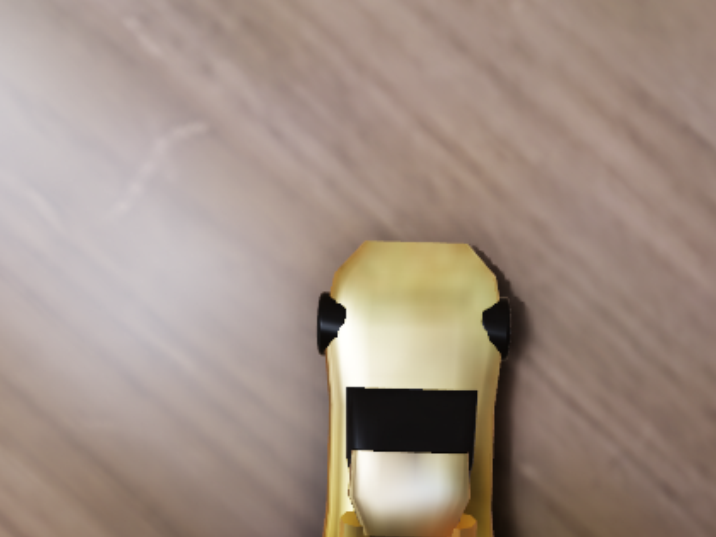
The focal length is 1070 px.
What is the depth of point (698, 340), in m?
0.171
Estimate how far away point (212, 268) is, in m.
0.170
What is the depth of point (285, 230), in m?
0.170
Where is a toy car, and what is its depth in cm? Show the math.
Location: (423, 363)
Opposite edges: (329, 426), (494, 429)
Apparent span = sqrt((494 - 329)^2 + (429 - 426)^2) = 165 px
True span ≈ 2.5 cm
Distance from the camera = focal length * true span / apparent span = 1070 * 2.5 / 165 = 16.2 cm
